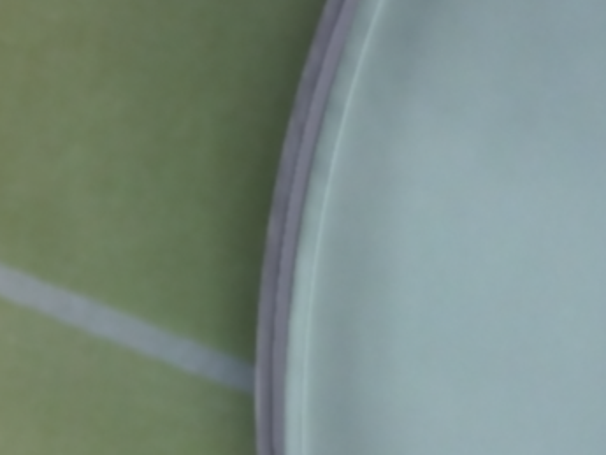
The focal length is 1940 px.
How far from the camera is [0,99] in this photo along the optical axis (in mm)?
177

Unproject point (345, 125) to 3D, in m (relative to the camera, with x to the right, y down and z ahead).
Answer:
(0.004, -0.009, 0.163)

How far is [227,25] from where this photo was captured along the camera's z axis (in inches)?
7.21

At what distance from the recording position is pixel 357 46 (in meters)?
0.148

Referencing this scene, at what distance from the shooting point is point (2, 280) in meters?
0.178

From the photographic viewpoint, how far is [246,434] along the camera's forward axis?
0.187 m

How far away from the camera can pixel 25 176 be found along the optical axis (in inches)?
7.03

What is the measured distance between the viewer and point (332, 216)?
0.543ft

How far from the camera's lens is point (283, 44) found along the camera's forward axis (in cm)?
18.5

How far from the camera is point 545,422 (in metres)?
0.177
